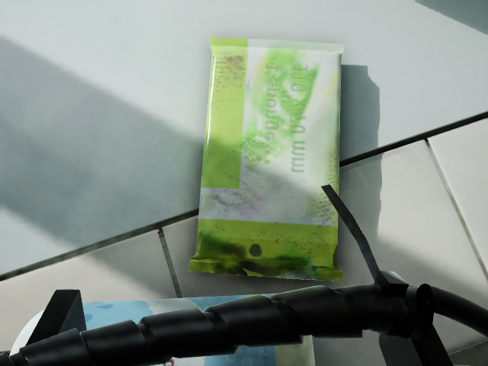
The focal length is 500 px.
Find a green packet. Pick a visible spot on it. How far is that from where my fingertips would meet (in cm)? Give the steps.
Where the fingertips would meet: pixel (239, 288), depth ~ 15.7 cm
Green packet: pixel (284, 206), depth ~ 25.3 cm
Ahead = object depth - fingertip depth = 25.3 - 15.7 = 9.6 cm
Right of the fingertips ~ 2.2 cm
Down from the fingertips ~ -2.1 cm
Distance = sqrt(ahead**2 + right**2 + down**2) = sqrt(9.6**2 + 2.2**2 + (-2.1)**2) = 10.1 cm
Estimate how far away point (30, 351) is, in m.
0.096
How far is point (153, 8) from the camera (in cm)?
29.8
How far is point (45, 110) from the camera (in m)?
0.284
